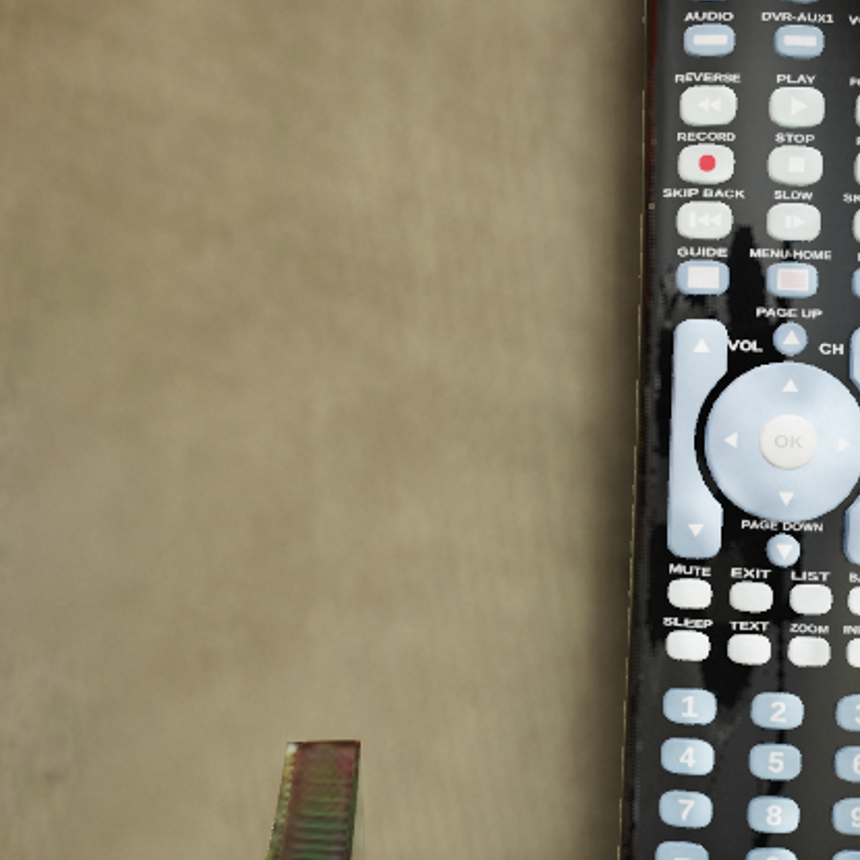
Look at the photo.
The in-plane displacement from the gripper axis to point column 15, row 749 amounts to 10.2 centimetres left and 4.6 centimetres down.
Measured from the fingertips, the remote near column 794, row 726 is 9.8 centimetres away.
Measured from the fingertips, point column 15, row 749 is 15.6 centimetres away.
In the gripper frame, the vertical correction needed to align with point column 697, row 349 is 2.7 centimetres up.
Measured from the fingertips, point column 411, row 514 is 12.2 centimetres away.
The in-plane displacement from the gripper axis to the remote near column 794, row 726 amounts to 3.0 centimetres right and 3.3 centimetres down.
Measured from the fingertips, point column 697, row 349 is 10.5 centimetres away.
